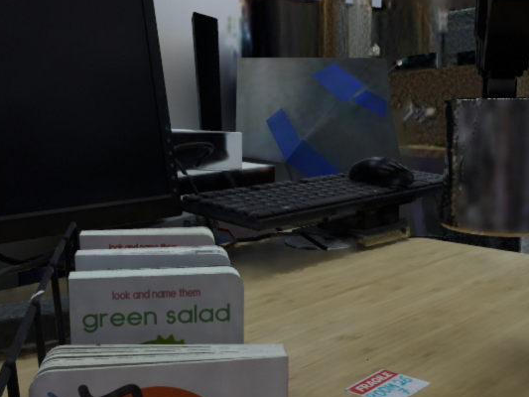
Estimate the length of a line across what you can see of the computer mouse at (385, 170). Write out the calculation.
Actual size ≈ 8.4 cm
Endpoints: (350, 168), (411, 172)
Apparent size = √((411 - 350)² + (172 - 168)²) = 61 px
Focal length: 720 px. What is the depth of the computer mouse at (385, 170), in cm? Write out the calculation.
Distance from the camera = focal length × actual size / apparent size = 720 × 8.4 / 61 = 99.1 cm
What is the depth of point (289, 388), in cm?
47.7
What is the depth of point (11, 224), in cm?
61.9
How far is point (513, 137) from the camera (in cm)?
43.3
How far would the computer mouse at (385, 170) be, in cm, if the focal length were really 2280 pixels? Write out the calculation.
Distance from the camera = focal length × actual size / apparent size = 2280 × 8.4 / 61 = 314.0 cm
